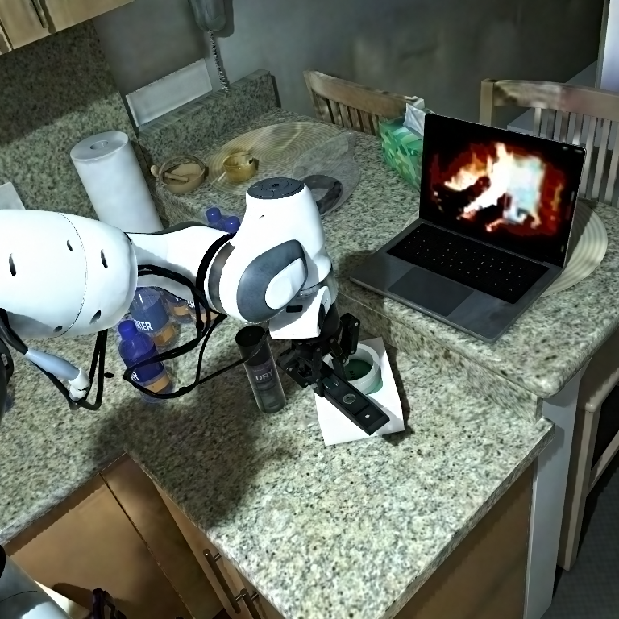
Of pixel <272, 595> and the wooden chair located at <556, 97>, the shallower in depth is pixel <272, 595>.
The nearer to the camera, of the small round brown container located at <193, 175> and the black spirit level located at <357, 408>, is the black spirit level.
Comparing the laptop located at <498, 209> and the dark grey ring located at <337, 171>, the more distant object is the dark grey ring.
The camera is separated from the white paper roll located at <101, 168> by 4.8 ft.
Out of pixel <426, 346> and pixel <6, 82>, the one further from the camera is pixel <6, 82>.
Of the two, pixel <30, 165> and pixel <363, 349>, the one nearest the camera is pixel <363, 349>.
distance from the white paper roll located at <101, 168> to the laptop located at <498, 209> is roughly 2.8 ft
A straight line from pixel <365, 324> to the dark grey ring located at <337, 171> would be 1.3 ft long.
